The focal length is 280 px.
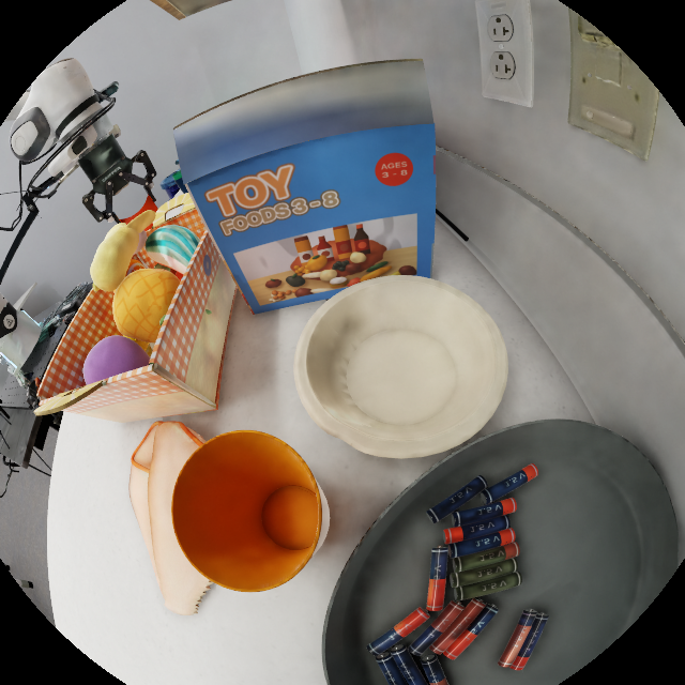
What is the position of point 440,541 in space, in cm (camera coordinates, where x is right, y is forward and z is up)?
(6.2, 13.9, -12.6)

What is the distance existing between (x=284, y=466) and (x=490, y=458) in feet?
0.450

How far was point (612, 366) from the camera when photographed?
0.141 m

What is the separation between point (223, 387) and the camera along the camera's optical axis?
0.244 metres

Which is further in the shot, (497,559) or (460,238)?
(460,238)

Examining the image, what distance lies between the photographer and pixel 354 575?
12.2cm

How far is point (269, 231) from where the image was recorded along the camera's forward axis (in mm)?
220

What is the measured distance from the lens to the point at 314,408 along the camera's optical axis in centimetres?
17.5

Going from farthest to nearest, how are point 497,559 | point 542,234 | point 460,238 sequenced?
point 460,238 → point 542,234 → point 497,559

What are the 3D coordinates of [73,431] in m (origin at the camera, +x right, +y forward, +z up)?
(-0.364, 0.237, -0.121)

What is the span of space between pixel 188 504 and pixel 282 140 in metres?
0.236

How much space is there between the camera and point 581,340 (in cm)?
17.3

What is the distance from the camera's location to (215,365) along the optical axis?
24.4 centimetres

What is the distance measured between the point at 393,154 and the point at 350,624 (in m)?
0.324

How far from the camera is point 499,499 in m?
0.146

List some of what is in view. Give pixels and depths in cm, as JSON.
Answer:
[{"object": "battery", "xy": [431, 632], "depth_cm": 9.4}, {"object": "orange cup", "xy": [258, 503], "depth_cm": 16.9}, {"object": "cream bowl", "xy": [367, 348], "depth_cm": 24.2}, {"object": "blue toy food box", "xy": [272, 164], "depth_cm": 17.4}]

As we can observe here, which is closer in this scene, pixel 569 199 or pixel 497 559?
pixel 497 559

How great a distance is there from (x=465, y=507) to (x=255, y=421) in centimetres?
17.3
